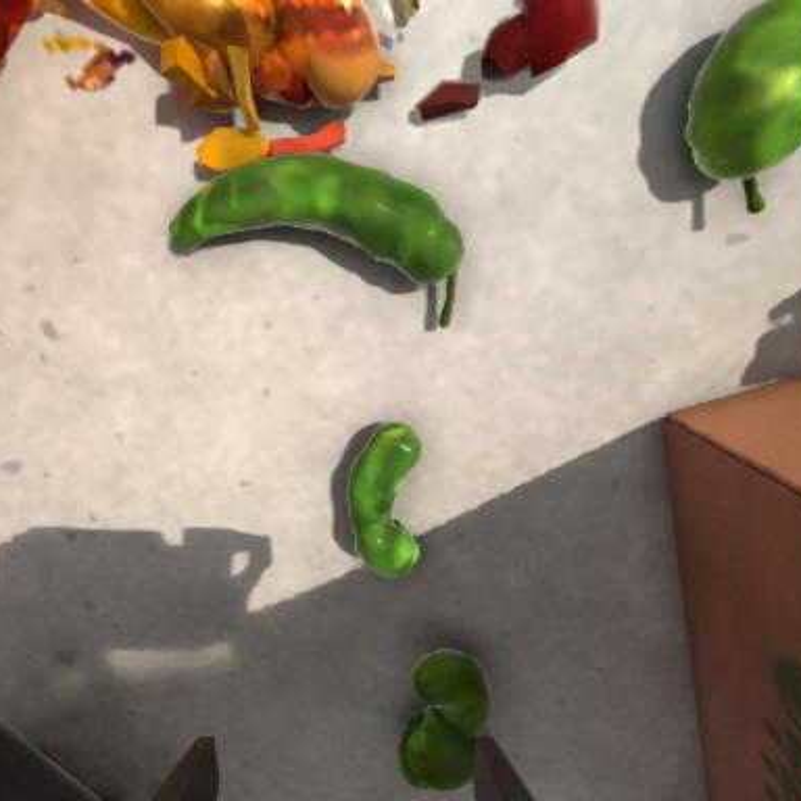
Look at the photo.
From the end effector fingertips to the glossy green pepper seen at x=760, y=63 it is 0.22 metres.
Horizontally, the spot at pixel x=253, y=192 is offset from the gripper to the left.
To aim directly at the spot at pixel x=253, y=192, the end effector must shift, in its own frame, up.
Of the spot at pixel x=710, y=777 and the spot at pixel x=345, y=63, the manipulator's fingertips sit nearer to the spot at pixel x=345, y=63.
